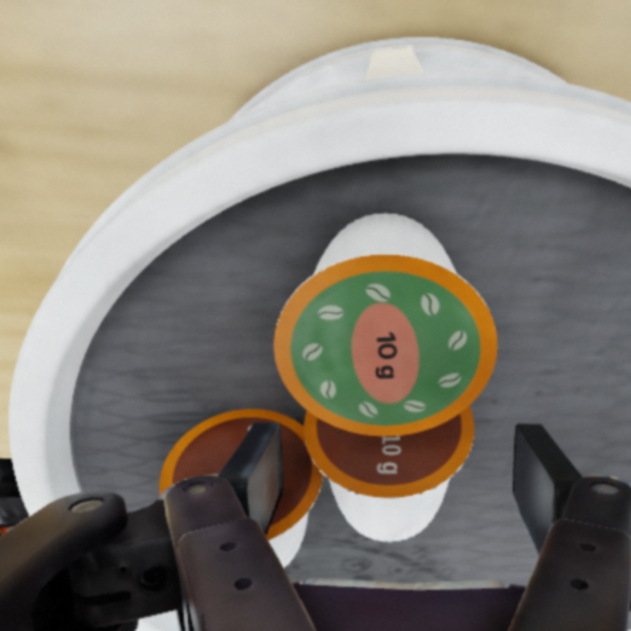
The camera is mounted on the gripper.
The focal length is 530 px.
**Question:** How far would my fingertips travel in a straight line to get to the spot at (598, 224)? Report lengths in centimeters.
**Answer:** Around 8.6cm

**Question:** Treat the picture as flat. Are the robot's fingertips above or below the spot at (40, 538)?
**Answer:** Above

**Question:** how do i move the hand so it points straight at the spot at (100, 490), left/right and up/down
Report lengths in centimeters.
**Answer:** Left by 11.4cm; down by 3.6cm

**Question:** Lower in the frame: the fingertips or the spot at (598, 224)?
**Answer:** The fingertips

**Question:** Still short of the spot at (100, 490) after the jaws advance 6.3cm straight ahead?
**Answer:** No

